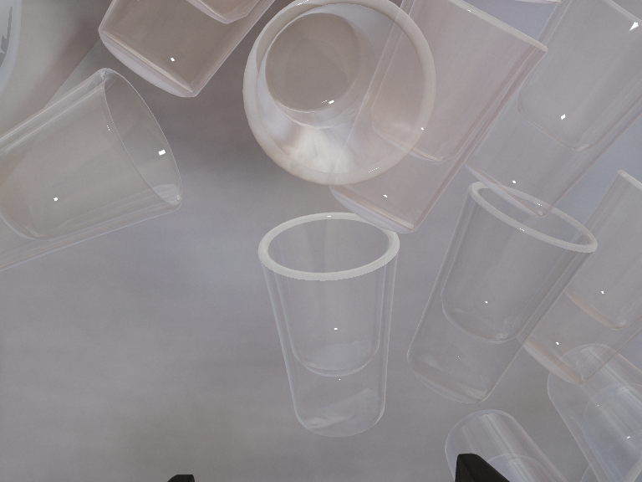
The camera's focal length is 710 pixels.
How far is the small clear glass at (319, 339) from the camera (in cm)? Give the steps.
Actual size ~ 5.6 cm
Opposite edges: (311, 431), (331, 212)
Size in pixels = sqrt((331 - 311)**2 + (431 - 212)**2) = 220 px
Depth = focal length * actual size / size in pixels = 710 * 5.6 / 220 = 18.1 cm
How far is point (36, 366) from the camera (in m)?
0.191
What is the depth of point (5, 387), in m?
0.191
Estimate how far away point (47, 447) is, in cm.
20.0
